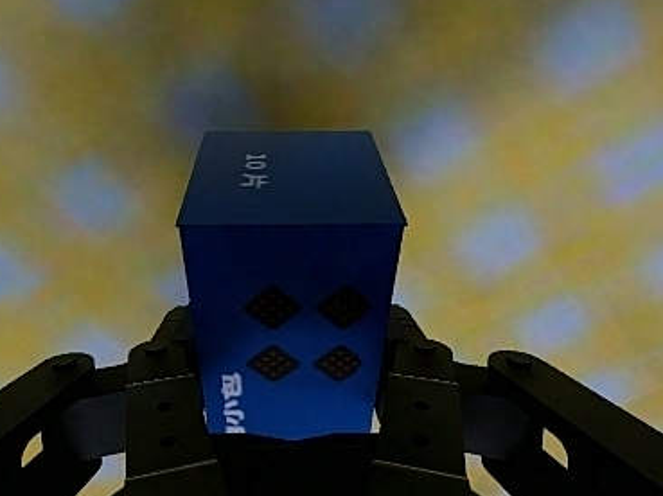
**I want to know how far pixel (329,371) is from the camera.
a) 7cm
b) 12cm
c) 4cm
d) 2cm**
b) 12cm

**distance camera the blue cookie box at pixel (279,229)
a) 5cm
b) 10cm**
b) 10cm

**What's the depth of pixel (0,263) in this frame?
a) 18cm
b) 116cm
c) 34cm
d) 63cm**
a) 18cm

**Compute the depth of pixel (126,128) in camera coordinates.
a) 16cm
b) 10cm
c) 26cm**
a) 16cm

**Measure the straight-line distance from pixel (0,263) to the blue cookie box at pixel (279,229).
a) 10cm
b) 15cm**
b) 15cm

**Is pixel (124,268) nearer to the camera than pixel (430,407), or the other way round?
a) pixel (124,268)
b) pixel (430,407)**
b) pixel (430,407)

